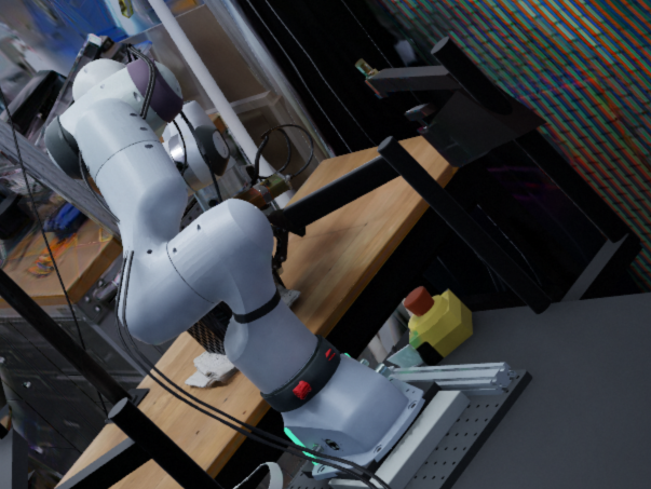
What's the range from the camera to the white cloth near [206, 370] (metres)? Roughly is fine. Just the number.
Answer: 4.2
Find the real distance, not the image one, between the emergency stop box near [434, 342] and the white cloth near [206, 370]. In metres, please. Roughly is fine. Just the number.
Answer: 0.6
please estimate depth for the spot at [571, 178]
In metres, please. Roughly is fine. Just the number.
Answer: 3.6
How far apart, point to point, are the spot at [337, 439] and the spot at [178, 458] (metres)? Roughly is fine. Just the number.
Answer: 0.4
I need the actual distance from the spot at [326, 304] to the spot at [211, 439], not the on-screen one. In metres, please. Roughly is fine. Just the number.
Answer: 0.3
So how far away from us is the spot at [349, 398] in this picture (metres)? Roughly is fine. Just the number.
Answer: 3.6
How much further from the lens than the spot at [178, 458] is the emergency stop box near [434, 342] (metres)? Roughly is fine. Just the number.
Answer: 0.6
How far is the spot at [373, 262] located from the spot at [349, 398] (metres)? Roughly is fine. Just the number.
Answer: 0.6
